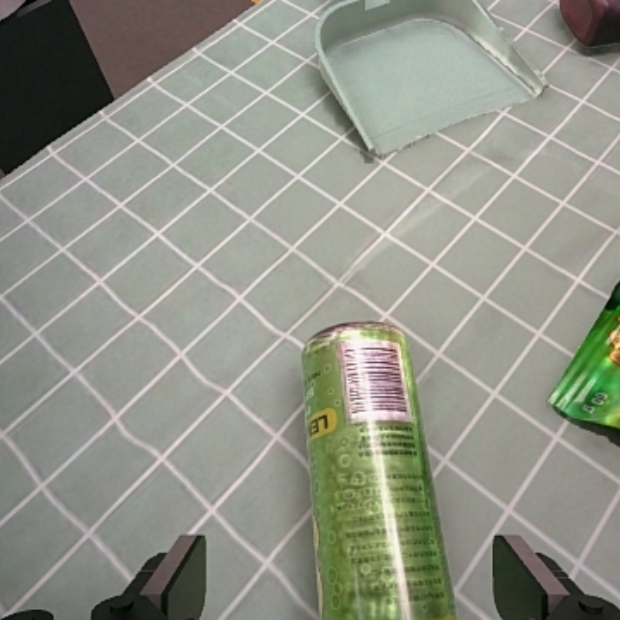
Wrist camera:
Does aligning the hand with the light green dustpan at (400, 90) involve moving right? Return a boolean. True
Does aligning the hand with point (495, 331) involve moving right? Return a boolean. True
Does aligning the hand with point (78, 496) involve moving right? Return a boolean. False
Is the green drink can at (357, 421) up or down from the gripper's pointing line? Up.
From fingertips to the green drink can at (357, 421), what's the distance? 75 mm.
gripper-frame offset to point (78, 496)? Left: 136 mm, down: 19 mm, forward: 111 mm.
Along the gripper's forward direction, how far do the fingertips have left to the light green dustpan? 244 mm.
